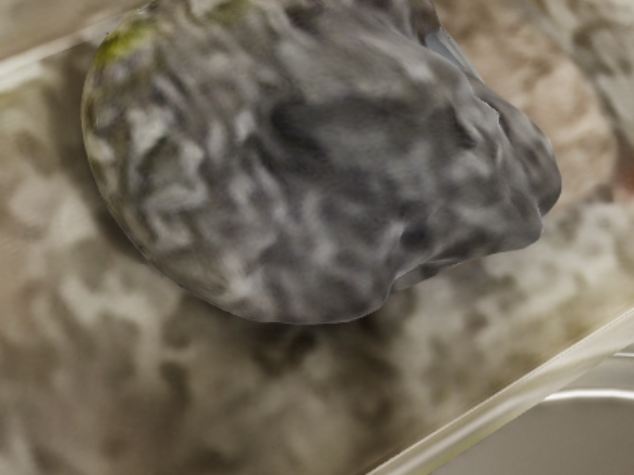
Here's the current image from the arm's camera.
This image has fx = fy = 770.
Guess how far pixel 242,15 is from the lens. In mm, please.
152 mm
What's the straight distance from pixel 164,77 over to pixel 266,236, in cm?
3.6 cm
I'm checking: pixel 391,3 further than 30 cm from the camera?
no
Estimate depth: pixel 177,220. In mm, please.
140 mm
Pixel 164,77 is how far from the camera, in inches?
5.5 in
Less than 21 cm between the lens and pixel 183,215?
yes
